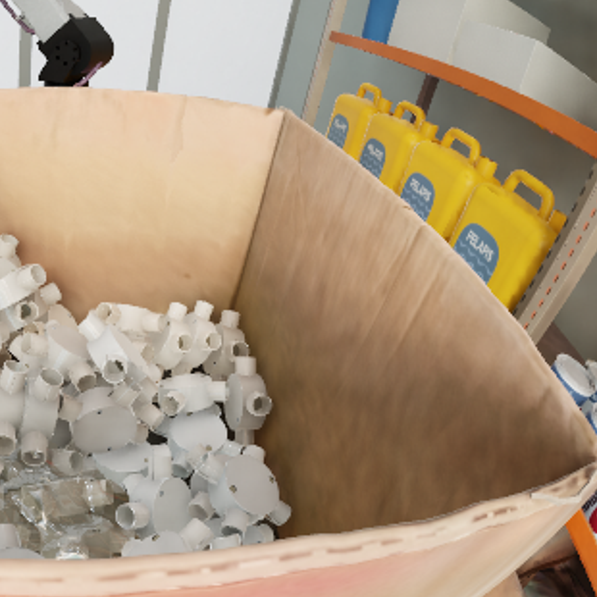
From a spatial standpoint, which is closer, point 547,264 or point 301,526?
point 301,526

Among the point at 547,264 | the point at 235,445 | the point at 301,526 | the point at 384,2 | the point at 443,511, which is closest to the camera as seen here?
the point at 443,511

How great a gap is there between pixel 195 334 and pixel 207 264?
8.9 centimetres

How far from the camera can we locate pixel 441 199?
1.004 meters

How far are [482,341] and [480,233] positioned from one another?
724 mm

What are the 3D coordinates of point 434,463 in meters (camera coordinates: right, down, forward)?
(0.082, 0.091, 0.256)

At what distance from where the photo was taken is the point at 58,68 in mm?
492

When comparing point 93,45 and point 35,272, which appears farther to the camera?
point 93,45

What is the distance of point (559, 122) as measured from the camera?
69.9 cm

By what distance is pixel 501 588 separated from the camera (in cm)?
70.0

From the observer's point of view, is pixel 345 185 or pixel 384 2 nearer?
pixel 345 185

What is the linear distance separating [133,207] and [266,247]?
15.3cm

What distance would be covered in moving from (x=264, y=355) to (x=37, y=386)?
24.4 cm

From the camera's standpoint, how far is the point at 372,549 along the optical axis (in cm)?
9.8

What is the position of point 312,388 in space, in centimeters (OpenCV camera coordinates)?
(1.3, 7.7, 40.3)

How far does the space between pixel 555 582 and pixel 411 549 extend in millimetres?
877

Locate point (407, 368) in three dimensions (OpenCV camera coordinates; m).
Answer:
(0.070, 0.042, 0.291)

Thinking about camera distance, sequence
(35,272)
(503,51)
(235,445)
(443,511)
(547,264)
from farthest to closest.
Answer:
(503,51) → (547,264) → (235,445) → (35,272) → (443,511)

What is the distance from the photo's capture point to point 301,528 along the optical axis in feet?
1.280

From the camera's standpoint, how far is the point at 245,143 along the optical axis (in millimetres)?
494

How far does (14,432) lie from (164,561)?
319 millimetres

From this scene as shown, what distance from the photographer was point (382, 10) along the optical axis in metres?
1.291

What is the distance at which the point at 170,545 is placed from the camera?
29.0 centimetres
